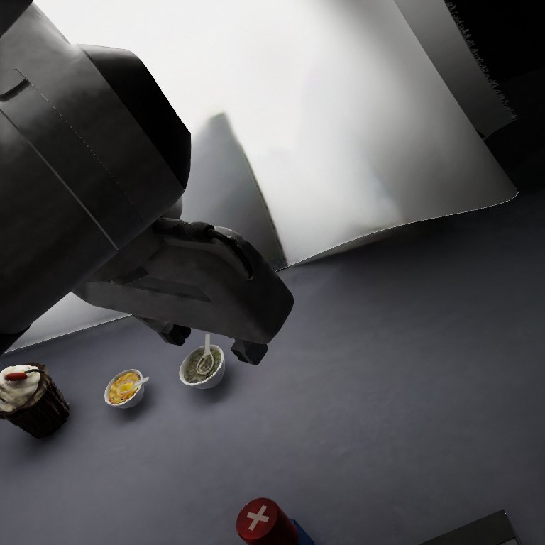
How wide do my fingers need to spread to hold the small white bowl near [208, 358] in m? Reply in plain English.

0.04 m or so.

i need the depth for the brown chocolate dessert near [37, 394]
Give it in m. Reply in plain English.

It's about 0.77 m away.

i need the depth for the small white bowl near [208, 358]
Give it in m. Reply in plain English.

Somewhere near 0.75 m.

